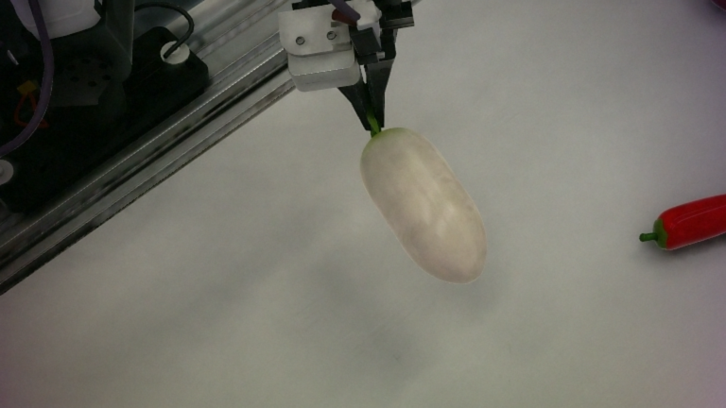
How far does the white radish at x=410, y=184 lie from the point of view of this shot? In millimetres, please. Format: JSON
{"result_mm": 970}

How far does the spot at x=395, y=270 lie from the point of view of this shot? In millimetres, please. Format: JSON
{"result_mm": 1094}

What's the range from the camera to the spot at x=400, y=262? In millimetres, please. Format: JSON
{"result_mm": 1098}

